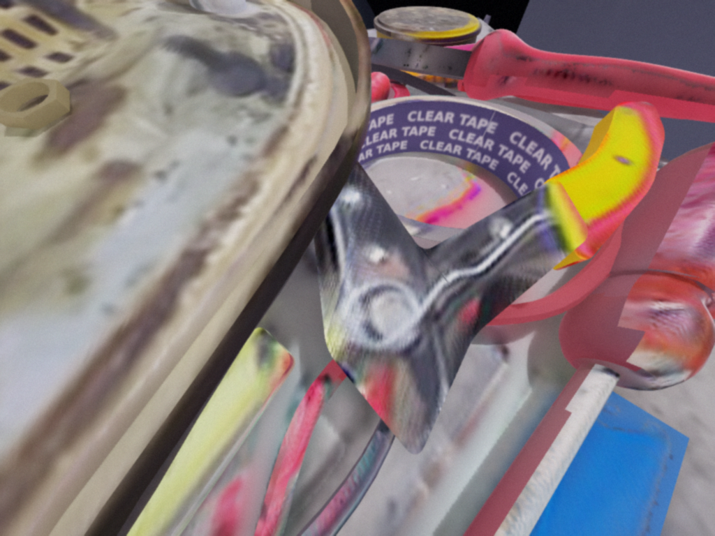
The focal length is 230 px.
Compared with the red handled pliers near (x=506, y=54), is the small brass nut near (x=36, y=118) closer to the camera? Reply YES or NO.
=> YES
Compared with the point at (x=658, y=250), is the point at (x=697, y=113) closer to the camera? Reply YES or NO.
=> NO
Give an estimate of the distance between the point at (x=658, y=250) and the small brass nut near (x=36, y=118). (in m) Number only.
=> 0.146
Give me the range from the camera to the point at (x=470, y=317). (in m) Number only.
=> 0.054
